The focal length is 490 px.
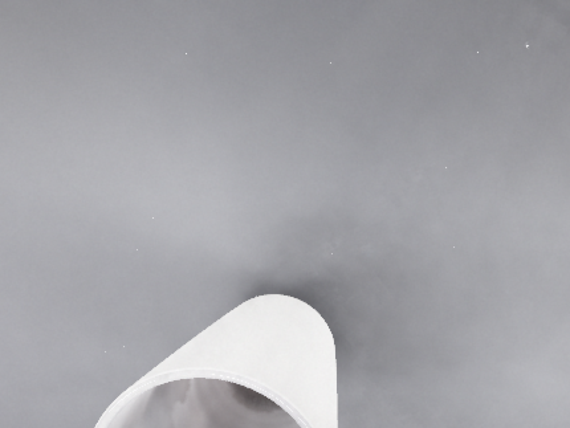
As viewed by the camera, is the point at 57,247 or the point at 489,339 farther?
the point at 57,247

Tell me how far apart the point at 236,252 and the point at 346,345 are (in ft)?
0.298

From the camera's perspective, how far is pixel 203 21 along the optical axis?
297 millimetres

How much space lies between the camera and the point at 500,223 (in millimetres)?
282

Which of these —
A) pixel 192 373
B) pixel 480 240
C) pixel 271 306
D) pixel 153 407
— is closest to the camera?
pixel 192 373

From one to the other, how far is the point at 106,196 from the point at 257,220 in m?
0.095

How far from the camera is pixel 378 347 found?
299mm

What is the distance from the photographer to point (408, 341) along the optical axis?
29.6 cm

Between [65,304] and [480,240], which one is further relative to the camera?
[65,304]

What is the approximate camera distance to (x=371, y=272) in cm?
29.5

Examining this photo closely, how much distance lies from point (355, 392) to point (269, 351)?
15.1 centimetres

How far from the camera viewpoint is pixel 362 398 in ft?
0.994

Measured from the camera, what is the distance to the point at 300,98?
0.293 meters

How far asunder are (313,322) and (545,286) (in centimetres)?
14.8

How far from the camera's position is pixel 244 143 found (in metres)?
0.300

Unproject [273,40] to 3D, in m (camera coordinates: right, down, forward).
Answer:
(-0.006, -0.100, 0.292)

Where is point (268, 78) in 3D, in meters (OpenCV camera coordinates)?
(-0.009, -0.079, 0.294)

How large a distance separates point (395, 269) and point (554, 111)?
129mm

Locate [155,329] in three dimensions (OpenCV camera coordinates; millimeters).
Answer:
(-83, 75, 319)

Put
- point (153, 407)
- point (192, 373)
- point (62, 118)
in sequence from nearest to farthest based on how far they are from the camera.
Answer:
point (192, 373), point (153, 407), point (62, 118)

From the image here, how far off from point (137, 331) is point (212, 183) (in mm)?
109

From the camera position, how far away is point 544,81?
272mm
